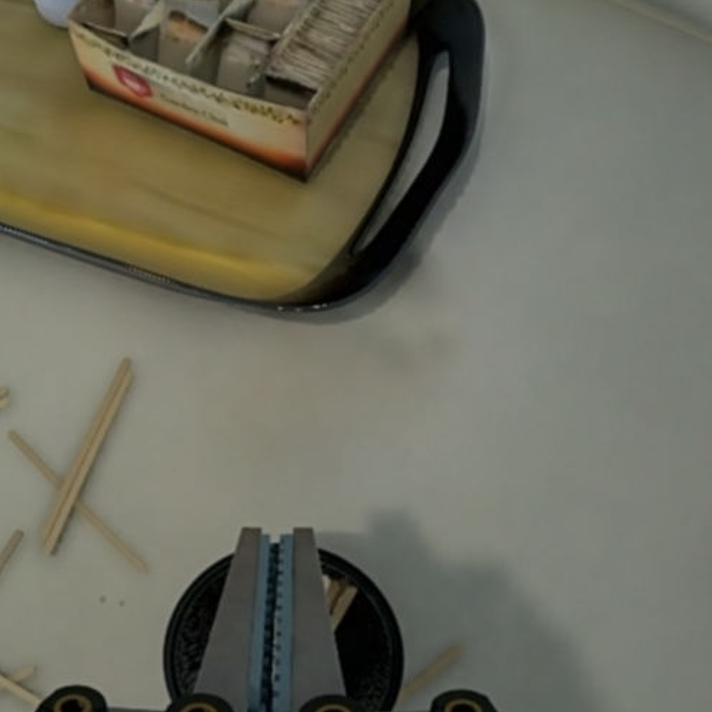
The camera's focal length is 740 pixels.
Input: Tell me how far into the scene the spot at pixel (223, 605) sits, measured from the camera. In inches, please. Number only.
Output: 5.5
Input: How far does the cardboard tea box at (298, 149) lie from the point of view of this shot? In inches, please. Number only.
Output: 15.6
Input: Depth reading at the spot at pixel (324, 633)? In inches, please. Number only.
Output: 5.2
